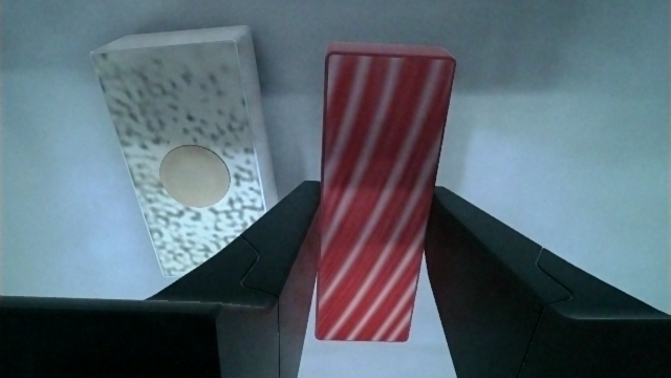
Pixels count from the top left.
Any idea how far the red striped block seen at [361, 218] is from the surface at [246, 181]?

About 41 mm.

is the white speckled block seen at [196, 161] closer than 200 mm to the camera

Yes.

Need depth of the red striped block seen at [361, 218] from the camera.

101 mm.

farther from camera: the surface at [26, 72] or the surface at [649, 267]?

The farther one is the surface at [649, 267].

